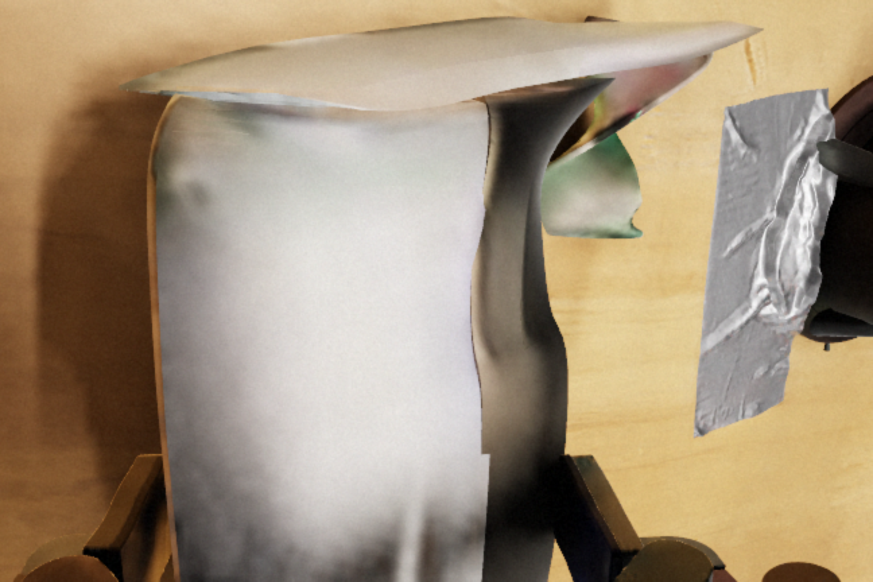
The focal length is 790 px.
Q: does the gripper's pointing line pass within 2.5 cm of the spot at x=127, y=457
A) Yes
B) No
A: B
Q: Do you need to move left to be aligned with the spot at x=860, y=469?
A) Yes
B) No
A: B
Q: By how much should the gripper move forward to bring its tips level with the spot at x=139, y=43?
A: 1.3 cm
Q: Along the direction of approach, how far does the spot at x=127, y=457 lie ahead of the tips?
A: 1.5 cm
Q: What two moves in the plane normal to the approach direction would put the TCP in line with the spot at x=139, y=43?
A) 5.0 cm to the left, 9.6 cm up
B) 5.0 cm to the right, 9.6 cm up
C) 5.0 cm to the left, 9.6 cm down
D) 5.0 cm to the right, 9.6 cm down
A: A
